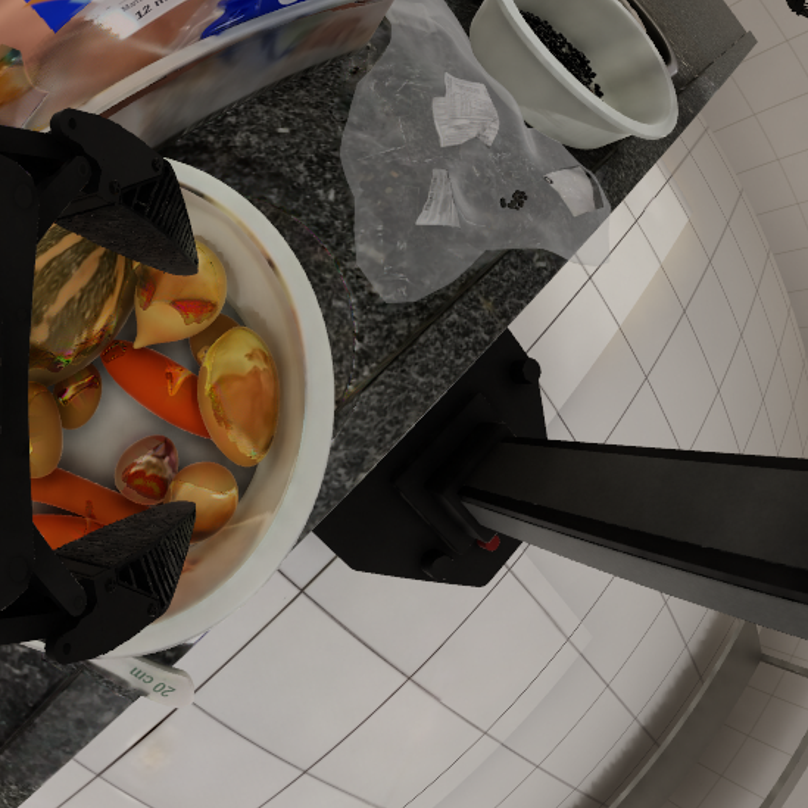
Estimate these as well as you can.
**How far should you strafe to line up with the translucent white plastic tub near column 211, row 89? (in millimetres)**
39 mm left or so.

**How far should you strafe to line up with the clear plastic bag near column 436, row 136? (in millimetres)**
110 mm right or so.

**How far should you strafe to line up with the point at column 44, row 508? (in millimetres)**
142 mm left or so.

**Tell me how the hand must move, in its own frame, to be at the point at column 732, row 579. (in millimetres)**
Move 380 mm right, 162 mm down and 142 mm forward.

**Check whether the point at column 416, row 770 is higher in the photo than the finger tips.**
No.

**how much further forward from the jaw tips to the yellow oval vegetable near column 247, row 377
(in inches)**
1.3 in more.

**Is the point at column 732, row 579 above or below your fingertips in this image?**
In the image, the point at column 732, row 579 is below the fingertips.

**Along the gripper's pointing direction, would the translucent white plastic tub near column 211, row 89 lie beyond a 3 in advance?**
no

